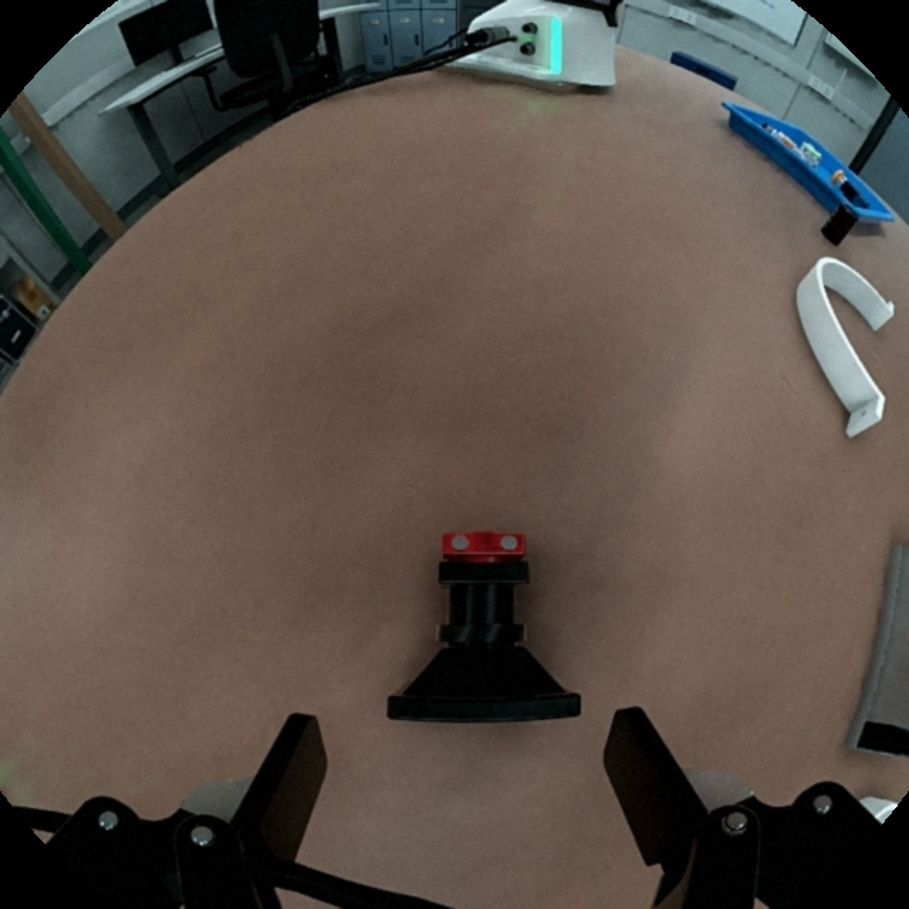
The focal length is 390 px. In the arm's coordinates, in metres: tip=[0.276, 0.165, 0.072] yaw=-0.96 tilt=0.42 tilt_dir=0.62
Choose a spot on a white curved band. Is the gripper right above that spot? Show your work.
White curved band: pixel (868, 300)
Spot straight below the gripper: (464, 714)
Error right in the image ≈ 0.359 m
Error up in the image ≈ 0.228 m
Image right, in the arm's axes = (cos(yaw), sin(yaw)) = (cos(-0.96), sin(-0.96)) = (0.574, -0.819)
Image up, in the arm's axes = (-sin(yaw), cos(yaw)) = (0.819, 0.574)
Move = error right × image right + error up × image up = 0.359 × (0.574, -0.819) + 0.228 × (0.819, 0.574) = (0.393, -0.163) m
Target = tip + move = (0.276, 0.165) + (0.393, -0.163) = (0.669, 0.002) m
Distance to move = √(0.393² + (-0.163)²) = 0.425 m
Lined up (within 0.02 m)? 0.425 ≥ 0.02, so no
